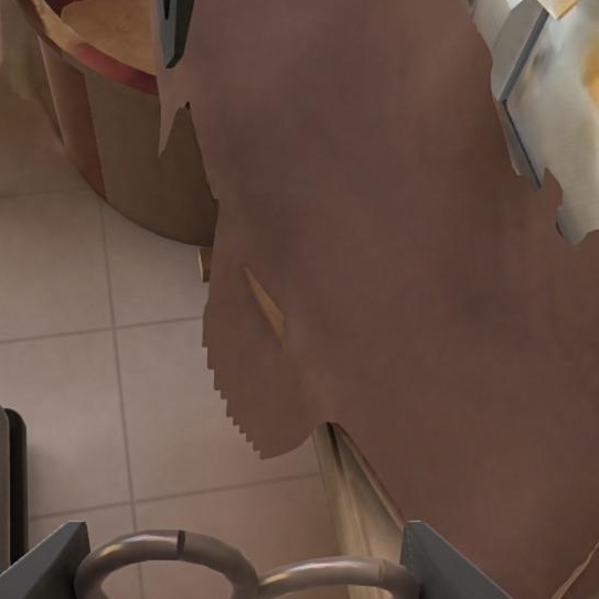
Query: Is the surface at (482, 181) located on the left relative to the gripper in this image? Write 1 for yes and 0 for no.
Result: 0
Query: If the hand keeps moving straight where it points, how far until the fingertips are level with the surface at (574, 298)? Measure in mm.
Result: Around 182 mm
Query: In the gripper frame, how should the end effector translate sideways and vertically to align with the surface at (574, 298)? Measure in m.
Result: Right by 0.130 m, down by 0.034 m
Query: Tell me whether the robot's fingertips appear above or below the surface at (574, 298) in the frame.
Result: Below
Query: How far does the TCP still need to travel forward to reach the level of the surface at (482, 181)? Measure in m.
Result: Around 0.233 m
